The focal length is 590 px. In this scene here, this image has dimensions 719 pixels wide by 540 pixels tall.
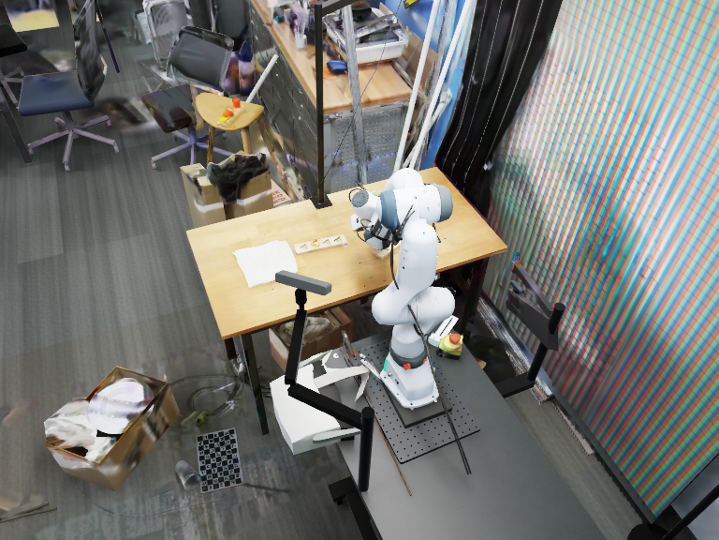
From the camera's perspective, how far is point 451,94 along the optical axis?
3.193 meters

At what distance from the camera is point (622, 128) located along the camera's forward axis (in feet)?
6.588

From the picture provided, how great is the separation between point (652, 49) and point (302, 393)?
146.4cm

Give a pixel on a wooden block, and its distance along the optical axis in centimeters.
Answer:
[318,243], 239.2 centimeters

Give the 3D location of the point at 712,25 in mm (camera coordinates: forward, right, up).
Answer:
(1614, 960, 662)

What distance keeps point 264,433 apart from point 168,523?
538mm

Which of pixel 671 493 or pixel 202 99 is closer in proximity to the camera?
pixel 671 493

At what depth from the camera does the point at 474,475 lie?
184.8 cm

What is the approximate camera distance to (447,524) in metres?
1.741

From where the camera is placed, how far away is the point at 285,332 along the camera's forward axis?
9.859 ft

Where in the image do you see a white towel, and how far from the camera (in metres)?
(276, 256), 2.361 metres

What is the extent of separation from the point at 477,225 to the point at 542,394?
3.211 feet

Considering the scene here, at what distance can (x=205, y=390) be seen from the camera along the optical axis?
9.606ft

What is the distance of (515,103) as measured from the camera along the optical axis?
247.0 cm

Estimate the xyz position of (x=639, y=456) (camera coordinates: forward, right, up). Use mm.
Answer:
(2388, 1127, -747)

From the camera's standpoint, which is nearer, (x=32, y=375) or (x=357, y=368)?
(x=357, y=368)

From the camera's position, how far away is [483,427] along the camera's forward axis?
6.446ft

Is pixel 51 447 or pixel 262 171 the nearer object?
pixel 51 447

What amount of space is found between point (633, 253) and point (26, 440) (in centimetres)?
271.1

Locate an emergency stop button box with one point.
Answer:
(446, 349)
